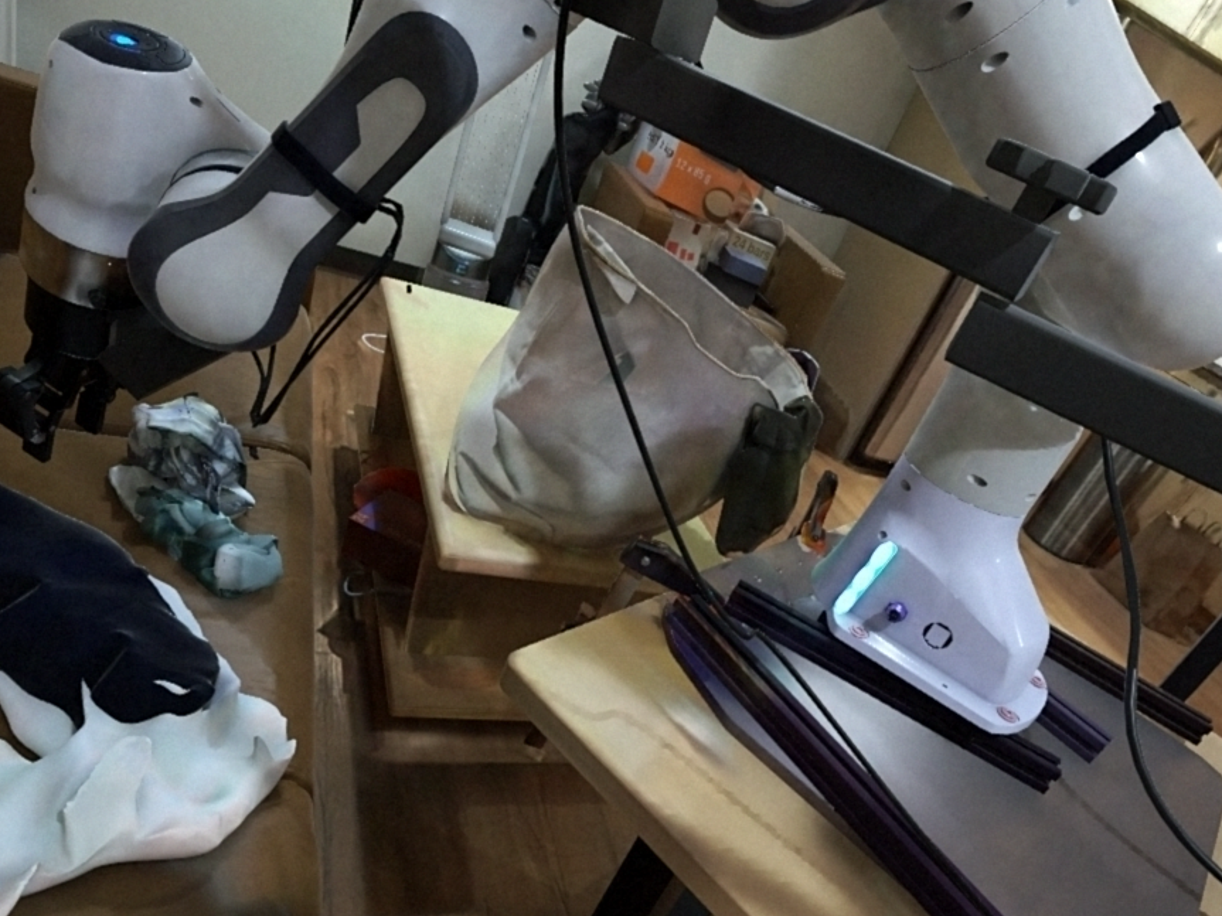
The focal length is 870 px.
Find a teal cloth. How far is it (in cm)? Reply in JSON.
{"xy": [201, 541], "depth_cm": 95.0}
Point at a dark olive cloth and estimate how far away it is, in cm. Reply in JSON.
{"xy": [778, 466], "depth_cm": 122.6}
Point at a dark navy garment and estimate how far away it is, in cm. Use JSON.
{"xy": [61, 630], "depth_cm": 74.3}
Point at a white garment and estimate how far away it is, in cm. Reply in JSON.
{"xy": [217, 765], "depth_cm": 74.4}
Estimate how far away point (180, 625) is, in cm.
81.5
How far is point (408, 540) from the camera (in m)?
1.581
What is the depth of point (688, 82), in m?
0.297
